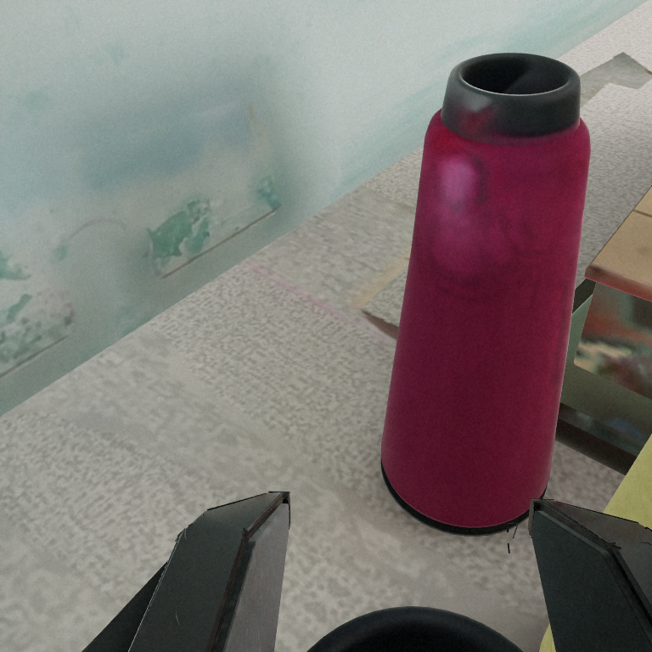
How far to the left or right of where the gripper is pointing is the magenta thread cone seen at <474, 371>, in centimetres? Just about 2.8cm to the right.
In the direction the gripper is pointing, how far off is the magenta thread cone seen at <474, 371>, in centimetres? 11.8cm along the approach axis.
